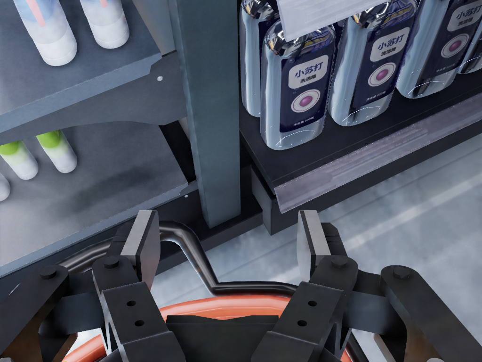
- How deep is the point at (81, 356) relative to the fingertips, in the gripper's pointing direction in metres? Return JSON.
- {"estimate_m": 0.152}
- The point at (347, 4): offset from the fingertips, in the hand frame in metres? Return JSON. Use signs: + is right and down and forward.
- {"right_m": 0.107, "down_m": -0.059, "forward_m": 0.352}
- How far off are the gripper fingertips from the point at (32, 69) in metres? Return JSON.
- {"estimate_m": 0.360}
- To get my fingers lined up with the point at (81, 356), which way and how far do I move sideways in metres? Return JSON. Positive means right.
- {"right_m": -0.123}
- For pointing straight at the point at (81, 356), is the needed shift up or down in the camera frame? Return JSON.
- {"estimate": "down"}
